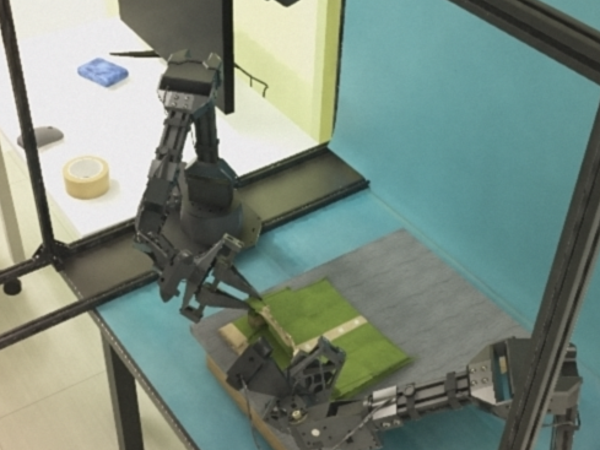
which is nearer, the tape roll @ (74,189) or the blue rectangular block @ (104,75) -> The tape roll is closest.
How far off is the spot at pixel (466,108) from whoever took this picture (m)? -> 1.73 metres, roughly.
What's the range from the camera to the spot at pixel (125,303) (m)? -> It's about 1.76 metres away.
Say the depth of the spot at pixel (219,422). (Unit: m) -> Around 1.54 metres.
